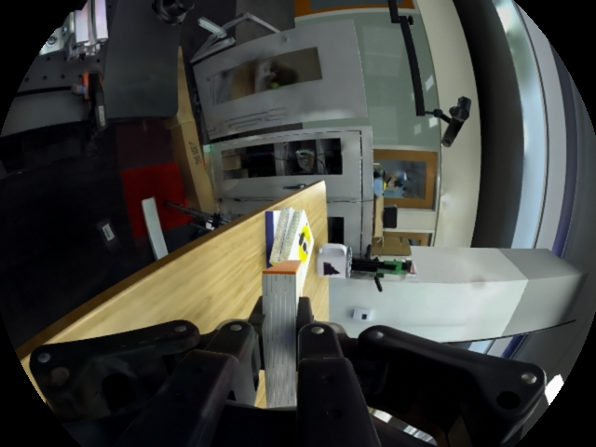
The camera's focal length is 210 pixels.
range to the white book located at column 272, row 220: 29.5 centimetres
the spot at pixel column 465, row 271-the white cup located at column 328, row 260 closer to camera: The white cup located at column 328, row 260
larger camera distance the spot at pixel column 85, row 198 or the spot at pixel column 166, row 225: The spot at pixel column 166, row 225
